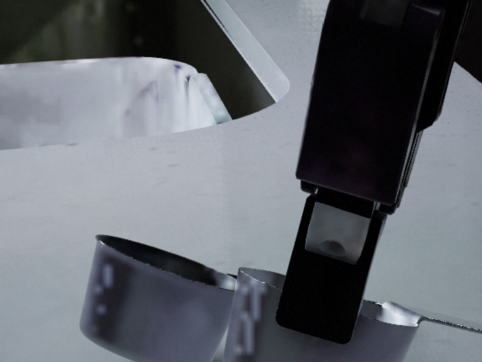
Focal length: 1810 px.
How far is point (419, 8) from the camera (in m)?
0.432
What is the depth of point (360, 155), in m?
0.456
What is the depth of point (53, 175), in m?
0.852
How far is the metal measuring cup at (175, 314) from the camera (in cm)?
59.9
